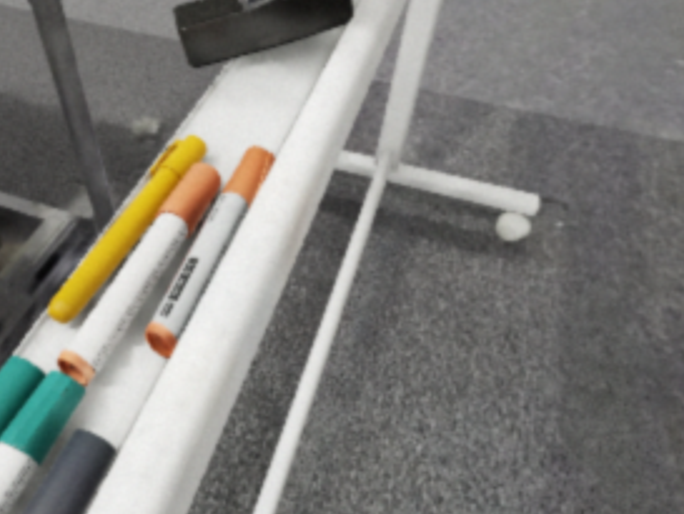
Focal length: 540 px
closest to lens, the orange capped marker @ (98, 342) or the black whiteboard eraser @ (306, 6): orange capped marker
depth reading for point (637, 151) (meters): 1.724
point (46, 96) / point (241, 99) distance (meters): 1.569
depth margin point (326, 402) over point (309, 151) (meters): 0.766
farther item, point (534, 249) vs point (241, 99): point (534, 249)
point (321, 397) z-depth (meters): 1.076
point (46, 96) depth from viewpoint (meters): 1.600
